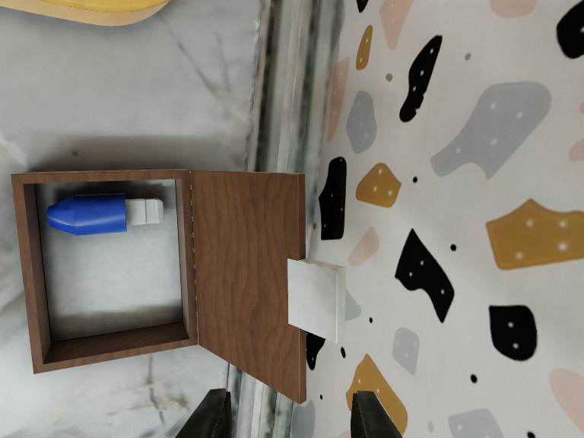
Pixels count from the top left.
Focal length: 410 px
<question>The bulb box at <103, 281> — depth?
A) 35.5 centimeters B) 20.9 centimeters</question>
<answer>B</answer>
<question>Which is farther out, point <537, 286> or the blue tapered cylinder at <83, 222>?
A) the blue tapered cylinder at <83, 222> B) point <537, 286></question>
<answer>A</answer>
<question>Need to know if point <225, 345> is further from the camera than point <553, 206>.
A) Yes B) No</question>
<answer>A</answer>
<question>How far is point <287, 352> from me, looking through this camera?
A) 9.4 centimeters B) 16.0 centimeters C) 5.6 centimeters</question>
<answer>B</answer>
